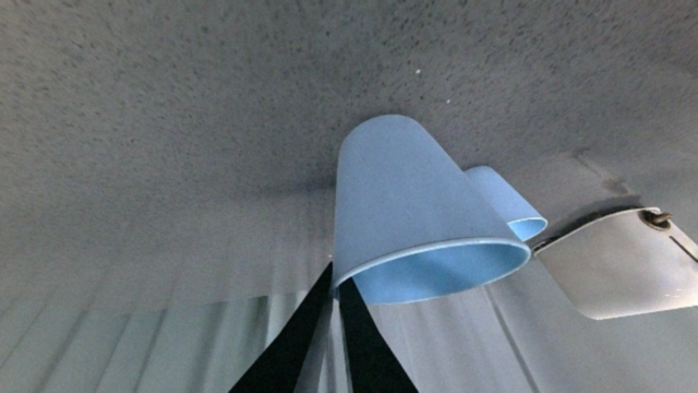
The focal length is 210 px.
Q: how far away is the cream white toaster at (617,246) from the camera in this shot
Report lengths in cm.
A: About 37.7 cm.
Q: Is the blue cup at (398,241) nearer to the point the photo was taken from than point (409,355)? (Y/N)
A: Y.
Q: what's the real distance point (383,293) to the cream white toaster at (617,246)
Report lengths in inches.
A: About 21.1 in.
